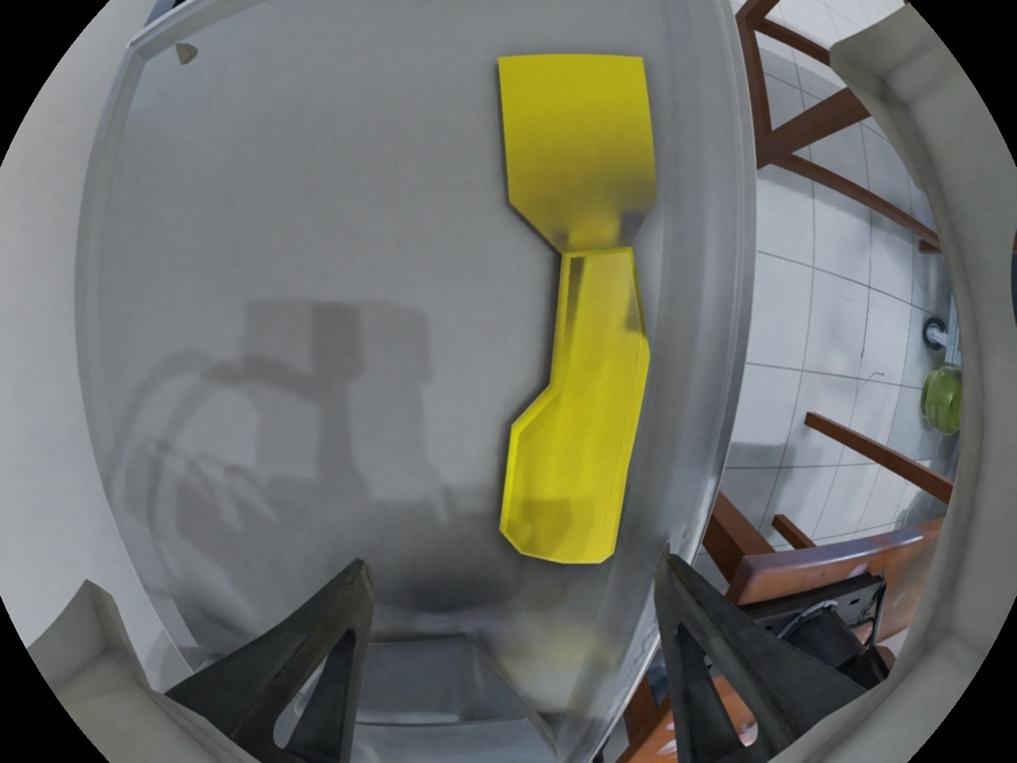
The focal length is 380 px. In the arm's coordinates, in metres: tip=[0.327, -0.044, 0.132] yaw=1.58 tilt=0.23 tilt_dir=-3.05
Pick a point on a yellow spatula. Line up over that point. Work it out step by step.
Yellow spatula: at (586, 430)
Going straight down, the gripper lands at: (516, 501)
Error right in the image ≈ 0.024 m
Error up in the image ≈ 0.029 m
Image right, in the arm's axes = (cos(yaw), sin(yaw)) = (cos(1.58), sin(1.58)) = (-0.009, 1.000)
Image up, in the arm's axes = (-sin(yaw), cos(yaw)) = (-1.000, -0.009)
Move = error right × image right + error up × image up = 0.024 × (-0.009, 1.000) + 0.029 × (-1.000, -0.009) = (-0.029, 0.024) m
Target = tip + move = (0.327, -0.044) + (-0.029, 0.024) = (0.298, -0.020) m
Distance to move = √((-0.029)² + 0.024²) = 0.038 m
Already lined up (within 0.02 m)? 0.038 ≥ 0.02, so no
